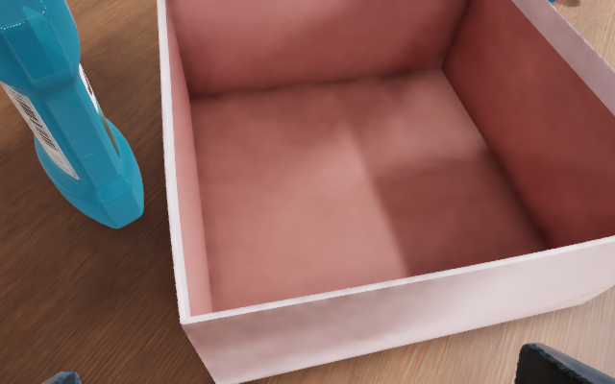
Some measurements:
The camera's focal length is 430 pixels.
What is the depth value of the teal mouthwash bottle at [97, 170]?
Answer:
about 0.196 m
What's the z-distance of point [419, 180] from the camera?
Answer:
about 0.261 m
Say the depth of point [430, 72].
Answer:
about 0.319 m
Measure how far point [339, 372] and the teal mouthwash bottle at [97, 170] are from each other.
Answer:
about 0.145 m
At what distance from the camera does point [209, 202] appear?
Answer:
about 0.243 m
